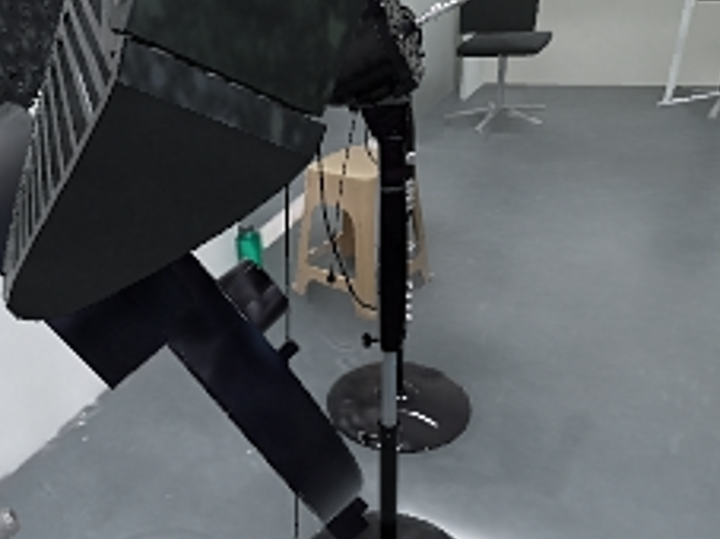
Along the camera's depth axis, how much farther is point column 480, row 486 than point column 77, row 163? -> Seen from the camera, point column 480, row 486 lies further off than point column 77, row 163 by about 1.581 meters.
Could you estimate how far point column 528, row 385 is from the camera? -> The camera is separated from point column 528, row 385 by 2.009 meters.
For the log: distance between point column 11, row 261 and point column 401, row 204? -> Point column 11, row 261 and point column 401, row 204 sit about 0.876 meters from each other.
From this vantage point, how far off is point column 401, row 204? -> Measured from the camera, point column 401, row 204 is 0.954 meters away.
